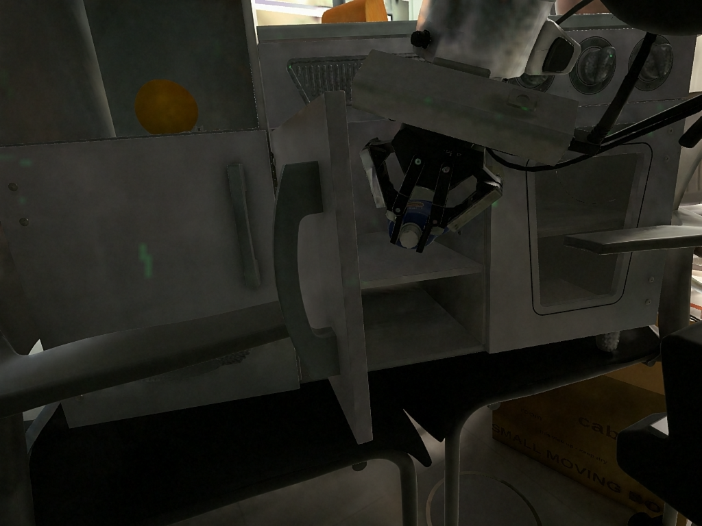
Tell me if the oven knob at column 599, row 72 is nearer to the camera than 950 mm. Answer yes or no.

yes

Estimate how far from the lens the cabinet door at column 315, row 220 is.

222 mm

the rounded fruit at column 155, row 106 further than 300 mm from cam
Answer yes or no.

yes

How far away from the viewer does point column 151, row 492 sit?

387 mm

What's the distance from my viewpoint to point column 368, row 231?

717 mm

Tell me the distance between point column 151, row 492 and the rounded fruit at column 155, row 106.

403 mm

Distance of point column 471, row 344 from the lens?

498 mm

